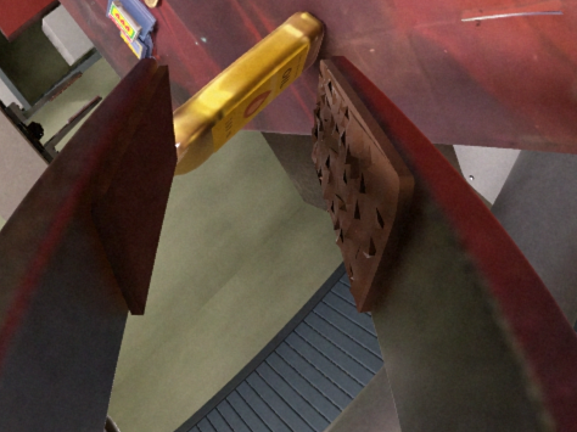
Checking: how far is the spot at pixel <31, 33> from my camera right now (cm)? Return JSON. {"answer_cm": 136.7}
The spot at pixel <498, 9> and the spot at pixel <476, 197>: which one is nearer to the camera? Return JSON. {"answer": "spot at pixel <476, 197>"}
Roughly how much farther back than the spot at pixel <132, 6> is the spot at pixel <285, 431> (cm)? Return JSON. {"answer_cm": 128.2}
Report the depth value at the spot at pixel <575, 205>. (in cm) Return JSON. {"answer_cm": 32.6}
The spot at pixel <20, 114> — depth (cm)? Return JSON. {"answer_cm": 32.7}
